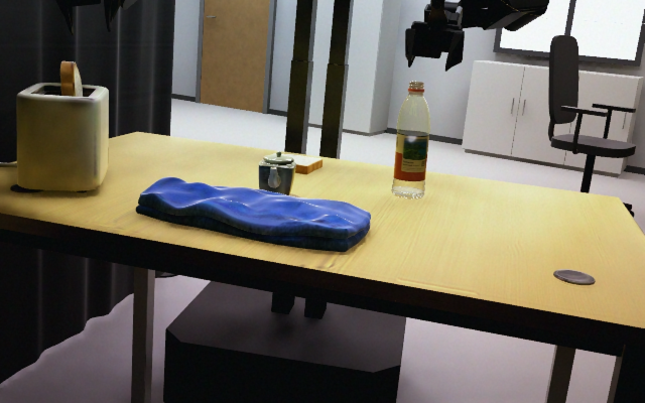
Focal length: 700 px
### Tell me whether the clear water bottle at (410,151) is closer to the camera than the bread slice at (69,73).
no

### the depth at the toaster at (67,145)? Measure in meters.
about 1.13m

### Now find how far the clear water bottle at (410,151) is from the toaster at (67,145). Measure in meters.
about 0.61m

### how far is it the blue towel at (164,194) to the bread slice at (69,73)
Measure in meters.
about 0.27m

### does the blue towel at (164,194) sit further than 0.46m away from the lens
yes

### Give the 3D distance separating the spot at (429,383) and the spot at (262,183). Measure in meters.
about 1.22m

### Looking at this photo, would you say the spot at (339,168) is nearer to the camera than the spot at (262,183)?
no

